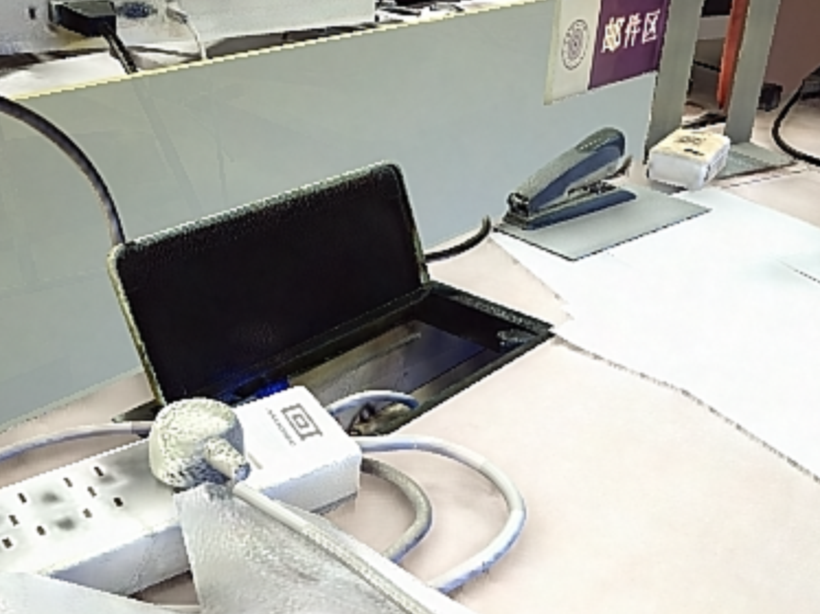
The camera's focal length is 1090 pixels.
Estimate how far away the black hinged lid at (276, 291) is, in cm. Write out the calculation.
Real size ≈ 9.4 cm
Edge pixels: (249, 204), (298, 358)
Size in pixels = √((298 − 249)² + (358 − 204)²) = 162 px
Depth = focal length × real size / size in pixels = 1090 × 9.4 / 162 = 63.2 cm
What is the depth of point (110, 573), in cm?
43.7
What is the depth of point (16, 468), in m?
0.536
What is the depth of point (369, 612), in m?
0.401
